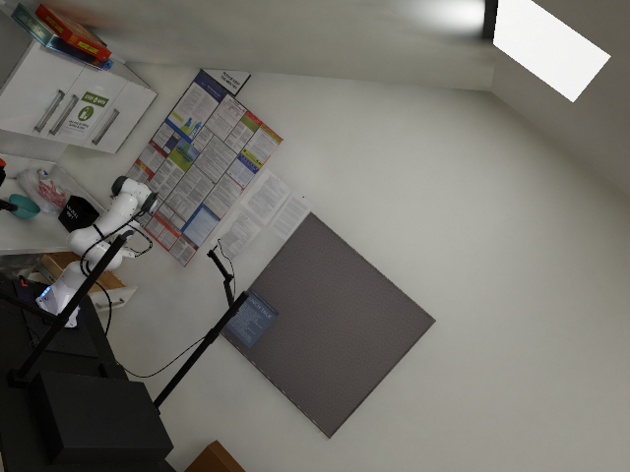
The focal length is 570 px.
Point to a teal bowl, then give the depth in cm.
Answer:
(30, 206), 318.7 cm

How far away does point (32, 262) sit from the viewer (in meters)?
2.967

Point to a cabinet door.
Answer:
[113,138]

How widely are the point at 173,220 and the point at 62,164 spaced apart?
87.2 centimetres

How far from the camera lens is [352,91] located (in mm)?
3118

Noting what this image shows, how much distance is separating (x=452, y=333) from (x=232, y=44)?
184.8 centimetres

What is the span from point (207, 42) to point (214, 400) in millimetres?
2012

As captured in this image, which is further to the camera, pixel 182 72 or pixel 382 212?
pixel 182 72

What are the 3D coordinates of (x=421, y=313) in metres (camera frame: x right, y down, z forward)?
(0.570, 0.412, 3.024)

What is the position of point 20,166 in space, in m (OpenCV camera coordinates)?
(-1.755, -0.413, 3.374)

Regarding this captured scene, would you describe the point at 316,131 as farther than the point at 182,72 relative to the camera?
No

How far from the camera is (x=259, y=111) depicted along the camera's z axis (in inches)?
128.46

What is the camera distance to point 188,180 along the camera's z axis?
338.1 cm

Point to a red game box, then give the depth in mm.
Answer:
(90, 42), 2573 mm

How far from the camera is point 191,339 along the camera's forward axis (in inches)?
133.55

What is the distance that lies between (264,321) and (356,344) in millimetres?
551

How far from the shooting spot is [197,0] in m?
2.185

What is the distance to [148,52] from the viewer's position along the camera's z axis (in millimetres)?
3179

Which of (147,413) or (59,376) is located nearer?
(59,376)

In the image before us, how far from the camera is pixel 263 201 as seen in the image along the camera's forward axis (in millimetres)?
3261
